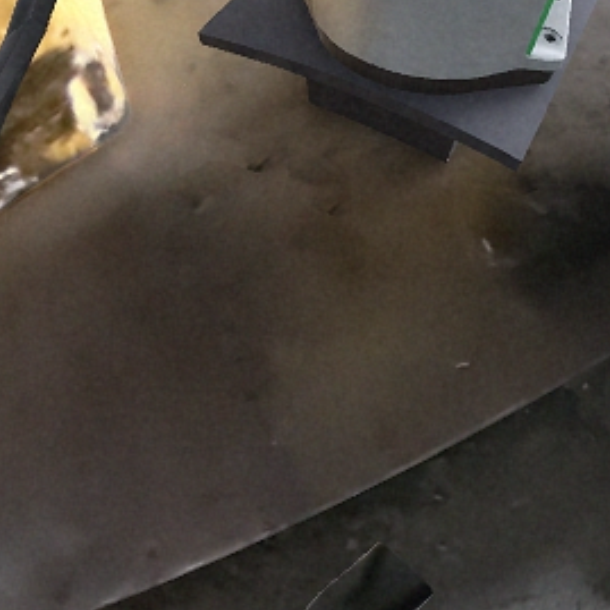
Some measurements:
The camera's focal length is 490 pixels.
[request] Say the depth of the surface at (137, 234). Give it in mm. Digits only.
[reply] 394
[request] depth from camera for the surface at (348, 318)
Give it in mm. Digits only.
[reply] 354
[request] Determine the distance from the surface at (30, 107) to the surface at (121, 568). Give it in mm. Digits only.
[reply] 359
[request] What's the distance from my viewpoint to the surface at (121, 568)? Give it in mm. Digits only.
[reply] 314
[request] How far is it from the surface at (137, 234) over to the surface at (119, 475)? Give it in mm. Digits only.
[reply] 192
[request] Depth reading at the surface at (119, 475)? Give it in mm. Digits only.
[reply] 336
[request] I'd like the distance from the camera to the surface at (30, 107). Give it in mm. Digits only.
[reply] 329
